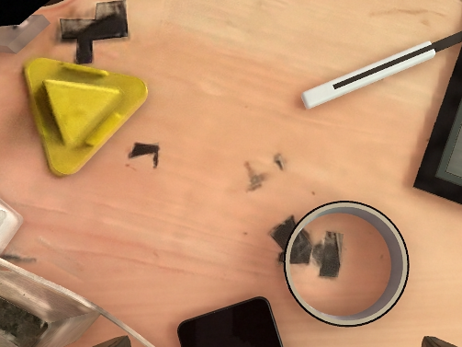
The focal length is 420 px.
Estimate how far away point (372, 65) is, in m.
0.323
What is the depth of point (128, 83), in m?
0.323
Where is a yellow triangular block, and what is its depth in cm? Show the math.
Position in the image: (63, 99)
Edges: (32, 61), (111, 136)
Span in pixels = sqrt((111 - 32)^2 + (136 - 61)^2) = 109 px
Physical span ≈ 8.7 cm
Distance from the camera = focal length * physical span / span in pixels = 420 * 8.7 / 109 = 33.5 cm
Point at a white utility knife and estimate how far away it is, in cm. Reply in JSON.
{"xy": [319, 93], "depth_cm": 32.1}
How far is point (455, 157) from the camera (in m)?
0.312
